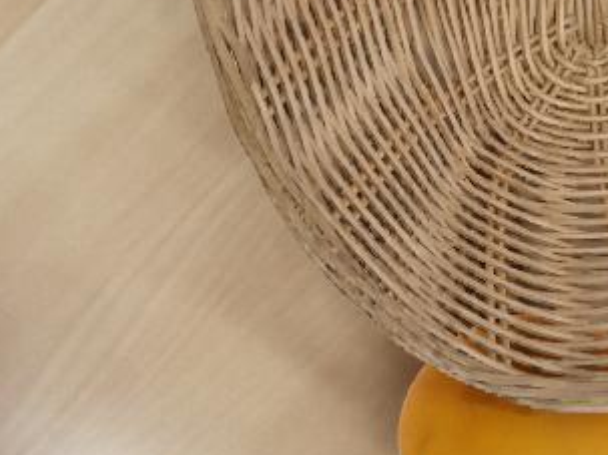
camera-to-spot at pixel <27, 351> distance ... 273 mm
sensor-to-spot at pixel <1, 125> distance ... 261 mm
the spot at pixel <378, 405> distance from lens ... 271 mm
camera range to the spot at pixel <334, 49> ... 226 mm
distance camera to the spot at pixel <7, 377> ... 275 mm
the spot at pixel <245, 133> depth (from camera) ... 205 mm
measured distance the spot at pixel <1, 125> to the spot at pixel <17, 367> ... 58 mm
